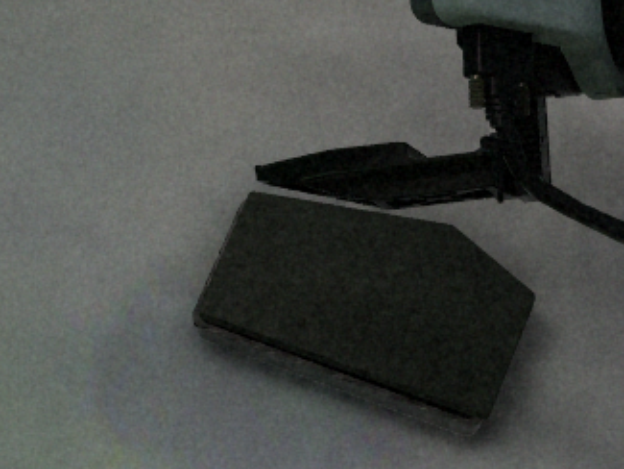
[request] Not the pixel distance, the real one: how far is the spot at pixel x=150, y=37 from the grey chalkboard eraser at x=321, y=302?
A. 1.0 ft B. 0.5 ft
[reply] B
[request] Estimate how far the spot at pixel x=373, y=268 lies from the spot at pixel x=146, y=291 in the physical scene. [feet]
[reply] 0.3 ft
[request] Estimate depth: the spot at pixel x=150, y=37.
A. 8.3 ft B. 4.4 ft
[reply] B
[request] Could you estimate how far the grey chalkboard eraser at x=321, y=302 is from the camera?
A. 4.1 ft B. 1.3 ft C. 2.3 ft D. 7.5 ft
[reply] A
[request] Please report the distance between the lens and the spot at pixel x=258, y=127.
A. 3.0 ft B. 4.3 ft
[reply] B
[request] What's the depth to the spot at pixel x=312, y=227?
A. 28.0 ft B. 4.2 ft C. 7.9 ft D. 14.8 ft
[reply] B
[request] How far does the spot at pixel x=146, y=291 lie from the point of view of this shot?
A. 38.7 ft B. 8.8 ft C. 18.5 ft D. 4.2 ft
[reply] D
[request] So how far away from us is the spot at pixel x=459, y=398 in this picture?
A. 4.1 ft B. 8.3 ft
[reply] A
